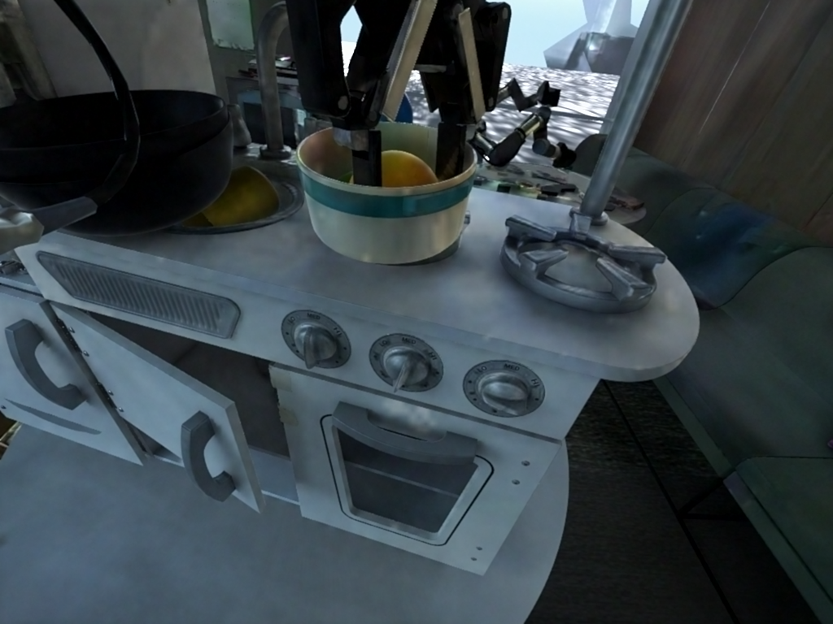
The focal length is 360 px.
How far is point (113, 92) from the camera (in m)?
0.32
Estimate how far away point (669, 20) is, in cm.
31.3
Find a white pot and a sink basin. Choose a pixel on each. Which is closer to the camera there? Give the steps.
White pot: at (397, 214), depth ≈ 21.7 cm
Sink basin: at (293, 199), depth ≈ 37.9 cm
Compare the depths: 21.7 < 37.9
Closer to the camera: white pot
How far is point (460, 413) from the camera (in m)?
0.30
